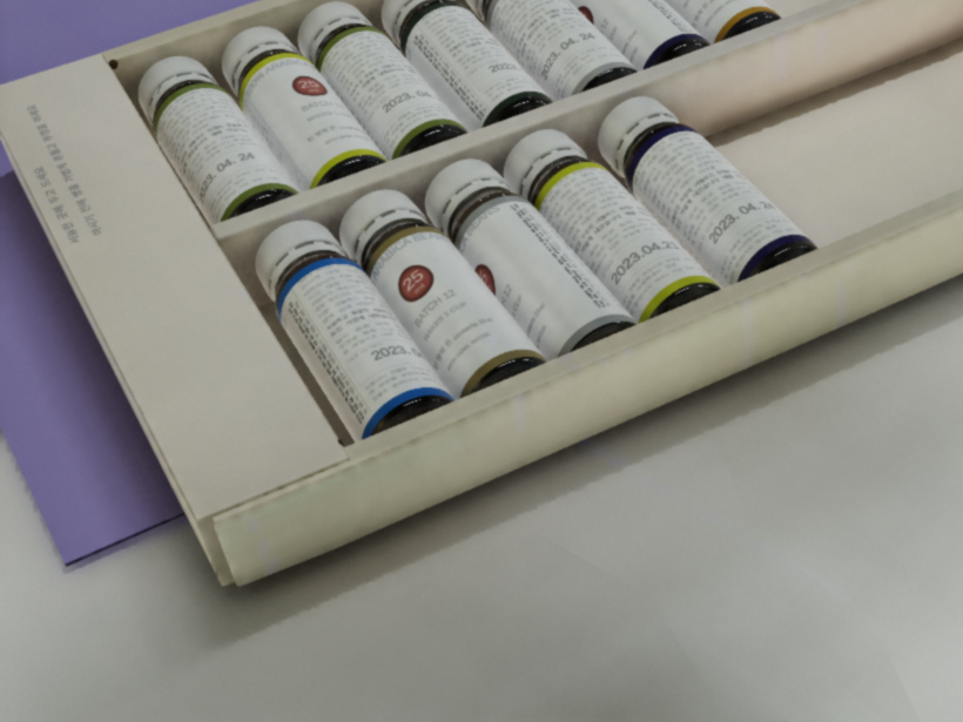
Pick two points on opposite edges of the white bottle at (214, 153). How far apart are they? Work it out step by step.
True size ~ 2.4 cm
Opposite edges: (179, 176), (254, 129)
Apparent size = sqrt((254 - 179)**2 + (176 - 129)**2) = 89 px
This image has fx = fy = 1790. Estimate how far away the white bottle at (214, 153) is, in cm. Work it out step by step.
Depth = focal length * true size / apparent size = 1790 * 2.4 / 89 = 48.3 cm
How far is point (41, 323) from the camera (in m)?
0.464
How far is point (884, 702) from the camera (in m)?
0.366
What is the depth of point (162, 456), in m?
0.390
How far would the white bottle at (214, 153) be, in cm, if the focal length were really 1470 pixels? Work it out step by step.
Depth = focal length * true size / apparent size = 1470 * 2.4 / 89 = 39.6 cm
